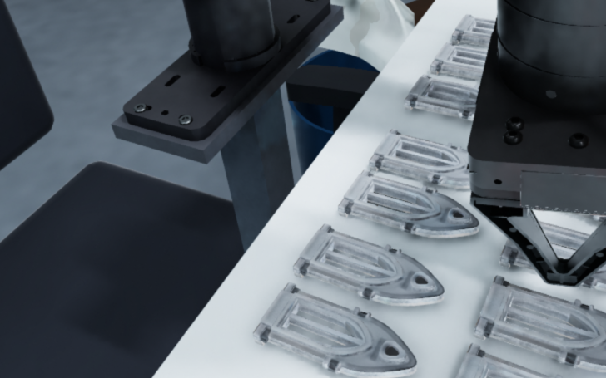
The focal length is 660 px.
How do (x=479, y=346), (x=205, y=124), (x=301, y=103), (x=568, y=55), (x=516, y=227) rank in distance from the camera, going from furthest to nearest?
(x=301, y=103), (x=205, y=124), (x=479, y=346), (x=516, y=227), (x=568, y=55)

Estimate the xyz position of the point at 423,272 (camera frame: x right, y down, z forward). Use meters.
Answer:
(0.062, 0.043, 0.337)

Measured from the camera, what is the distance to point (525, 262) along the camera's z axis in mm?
336

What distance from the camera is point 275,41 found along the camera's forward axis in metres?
0.491

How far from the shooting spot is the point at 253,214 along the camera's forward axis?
23.63 inches

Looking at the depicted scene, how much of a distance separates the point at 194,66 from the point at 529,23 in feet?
1.108

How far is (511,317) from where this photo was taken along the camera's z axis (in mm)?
316

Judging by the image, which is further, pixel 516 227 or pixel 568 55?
pixel 516 227

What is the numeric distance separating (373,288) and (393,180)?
83mm

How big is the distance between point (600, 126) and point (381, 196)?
18.9 cm

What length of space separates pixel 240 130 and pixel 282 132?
1.78 inches

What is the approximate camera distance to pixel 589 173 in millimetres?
191

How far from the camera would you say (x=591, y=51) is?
0.187m

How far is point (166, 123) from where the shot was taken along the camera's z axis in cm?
44.1

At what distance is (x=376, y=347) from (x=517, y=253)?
0.305 feet

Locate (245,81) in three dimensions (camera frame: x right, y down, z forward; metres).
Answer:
(-0.041, -0.077, 0.470)

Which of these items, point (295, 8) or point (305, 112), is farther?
point (305, 112)

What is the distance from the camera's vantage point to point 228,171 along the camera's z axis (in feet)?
1.891

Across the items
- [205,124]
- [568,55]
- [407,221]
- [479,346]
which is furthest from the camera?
[205,124]

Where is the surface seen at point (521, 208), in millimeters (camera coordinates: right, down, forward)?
(78, 7, 233)

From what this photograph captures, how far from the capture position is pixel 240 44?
0.470 m

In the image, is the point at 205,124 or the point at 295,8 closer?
the point at 205,124

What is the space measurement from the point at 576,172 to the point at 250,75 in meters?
0.316
